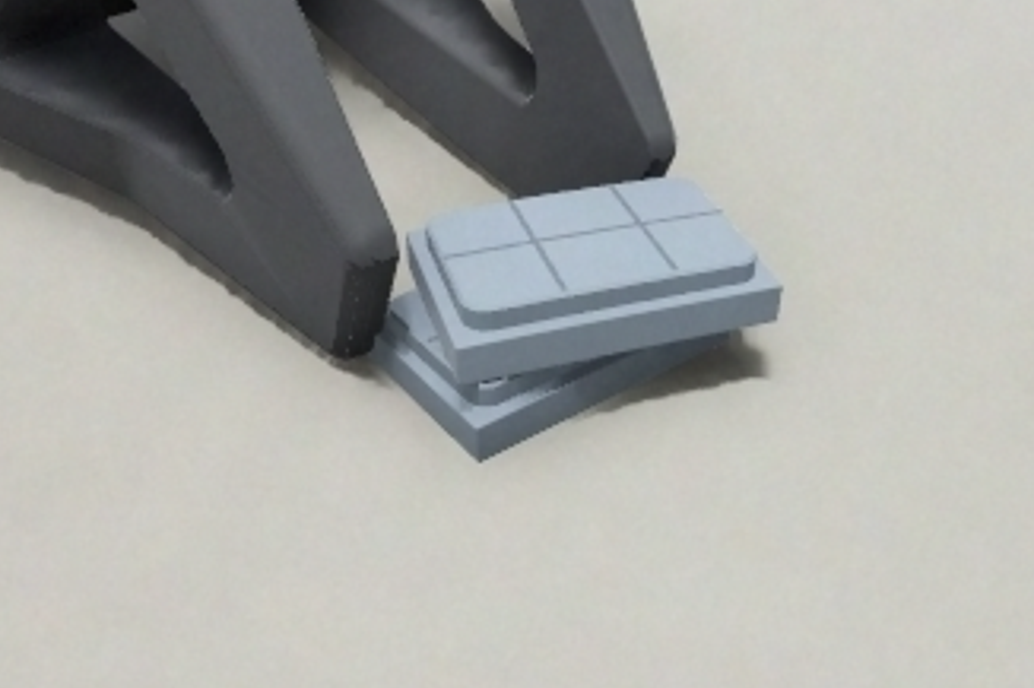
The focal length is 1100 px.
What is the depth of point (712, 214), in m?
0.08
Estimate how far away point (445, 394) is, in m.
0.07
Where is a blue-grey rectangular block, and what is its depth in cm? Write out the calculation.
Location: (562, 267)
Endpoints: (425, 304), (744, 239)
Size in the image = sqrt((744 - 425)**2 + (304 - 239)**2) = 326 px
True size ~ 2.3 cm
Depth = focal length * true size / size in the image = 1100 * 2.3 / 326 = 7.8 cm
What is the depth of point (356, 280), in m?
0.07
